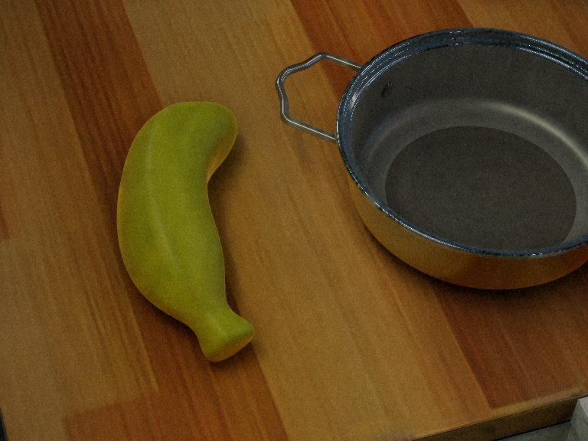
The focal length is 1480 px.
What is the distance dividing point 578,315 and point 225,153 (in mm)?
122

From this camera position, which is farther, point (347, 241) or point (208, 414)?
point (347, 241)

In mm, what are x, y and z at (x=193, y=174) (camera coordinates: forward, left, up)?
(447, 30, 14)

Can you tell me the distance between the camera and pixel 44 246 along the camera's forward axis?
0.463 meters

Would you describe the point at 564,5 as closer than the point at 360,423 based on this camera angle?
No

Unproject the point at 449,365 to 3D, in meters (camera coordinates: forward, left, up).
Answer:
(0.441, -0.046, -0.043)

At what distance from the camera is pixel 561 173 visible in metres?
0.494

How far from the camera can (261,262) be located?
46.3 cm

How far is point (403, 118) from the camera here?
0.504 m

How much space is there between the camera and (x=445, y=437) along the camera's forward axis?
1.403 feet

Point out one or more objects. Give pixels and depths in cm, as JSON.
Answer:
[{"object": "yellow banana", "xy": [168, 164], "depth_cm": 44.5}, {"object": "steel pot", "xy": [498, 200], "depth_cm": 48.4}]

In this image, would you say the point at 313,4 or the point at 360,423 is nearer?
the point at 360,423

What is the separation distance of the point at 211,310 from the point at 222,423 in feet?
0.106

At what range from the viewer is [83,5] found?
53.7 cm

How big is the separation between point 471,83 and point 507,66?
14 mm

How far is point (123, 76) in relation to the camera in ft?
1.688

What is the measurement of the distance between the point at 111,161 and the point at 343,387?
0.376ft

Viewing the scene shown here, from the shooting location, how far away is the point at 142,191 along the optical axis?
1.440 feet
